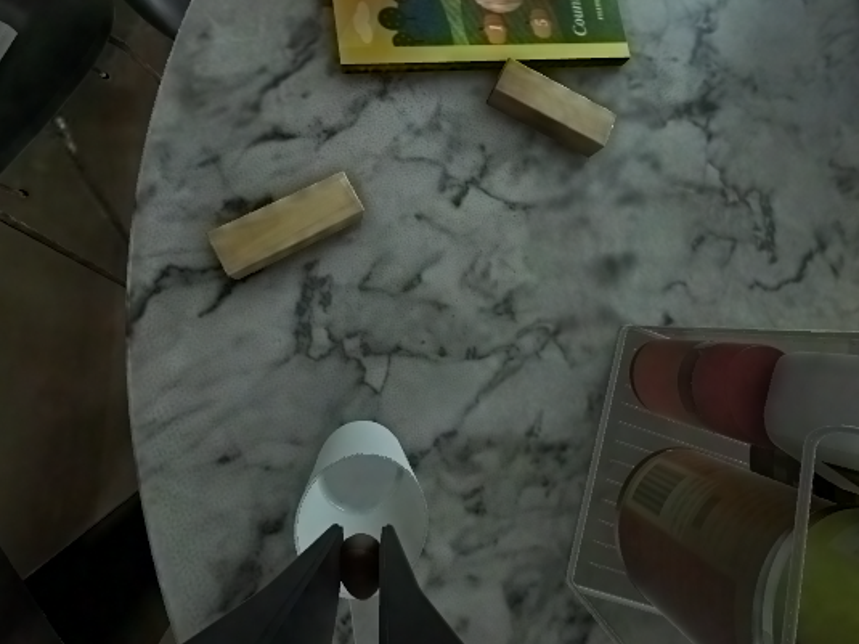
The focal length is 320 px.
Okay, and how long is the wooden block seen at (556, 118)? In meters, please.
About 0.077 meters.
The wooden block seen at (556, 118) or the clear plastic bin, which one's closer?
The clear plastic bin.
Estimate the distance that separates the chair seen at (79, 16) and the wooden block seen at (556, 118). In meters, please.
About 0.681 meters.
